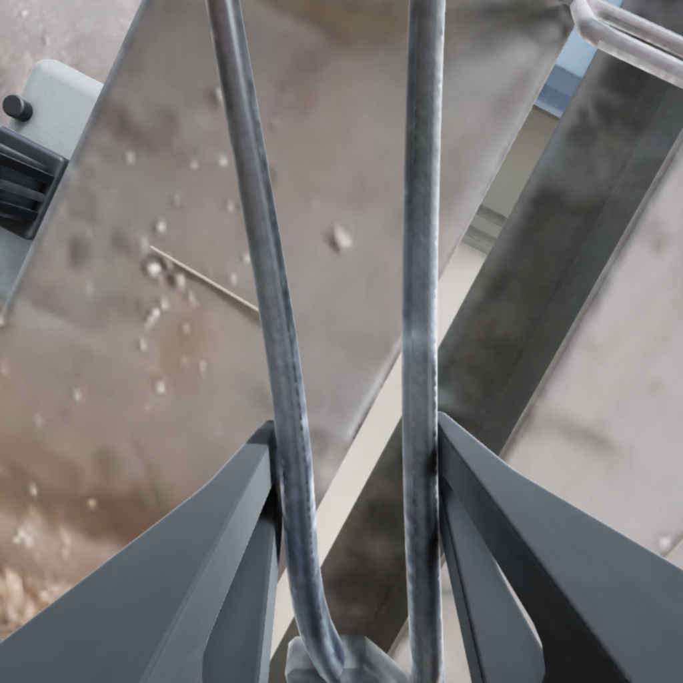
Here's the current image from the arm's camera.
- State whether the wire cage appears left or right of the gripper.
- right
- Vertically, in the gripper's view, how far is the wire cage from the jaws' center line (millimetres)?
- up: 80 mm
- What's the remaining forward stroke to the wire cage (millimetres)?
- approx. 72 mm
